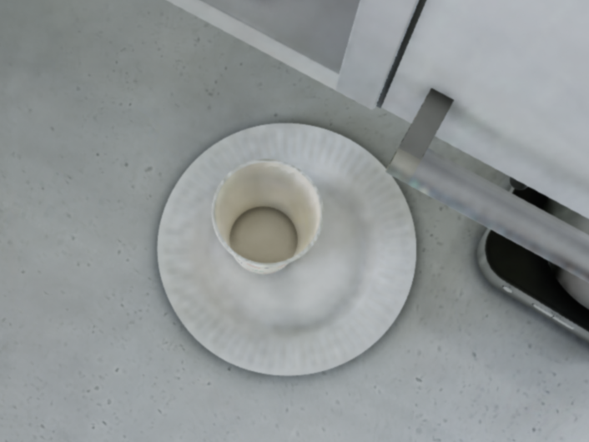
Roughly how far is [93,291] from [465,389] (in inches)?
13.23

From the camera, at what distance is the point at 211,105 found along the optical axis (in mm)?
980

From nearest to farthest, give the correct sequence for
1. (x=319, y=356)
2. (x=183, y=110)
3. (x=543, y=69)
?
(x=543, y=69)
(x=319, y=356)
(x=183, y=110)

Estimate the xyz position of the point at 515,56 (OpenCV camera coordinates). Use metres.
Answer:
(0.074, -0.056, 0.361)

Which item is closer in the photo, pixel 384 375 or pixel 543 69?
pixel 543 69

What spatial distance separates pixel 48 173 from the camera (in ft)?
3.138

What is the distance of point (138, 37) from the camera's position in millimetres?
991

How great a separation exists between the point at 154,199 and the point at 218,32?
17.0 cm

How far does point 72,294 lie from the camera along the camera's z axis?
3.061 ft

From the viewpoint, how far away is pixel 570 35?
1.086 feet

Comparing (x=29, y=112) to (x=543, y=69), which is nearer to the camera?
(x=543, y=69)

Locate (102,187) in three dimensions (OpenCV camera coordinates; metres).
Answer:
(-0.172, -0.030, 0.956)

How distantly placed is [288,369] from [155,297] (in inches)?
5.27

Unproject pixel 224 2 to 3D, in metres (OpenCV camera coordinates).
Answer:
(-0.029, -0.092, 0.449)

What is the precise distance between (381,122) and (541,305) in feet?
0.723

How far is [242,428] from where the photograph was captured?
91.6 cm

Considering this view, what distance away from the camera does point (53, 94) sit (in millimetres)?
973

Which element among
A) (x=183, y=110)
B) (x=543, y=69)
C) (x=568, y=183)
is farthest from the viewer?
(x=183, y=110)

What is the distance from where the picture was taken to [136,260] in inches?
37.14

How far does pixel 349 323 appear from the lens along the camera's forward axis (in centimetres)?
92.8

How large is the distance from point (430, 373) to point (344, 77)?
0.538 metres

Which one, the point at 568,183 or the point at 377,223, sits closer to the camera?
the point at 568,183

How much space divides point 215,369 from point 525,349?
27.4cm
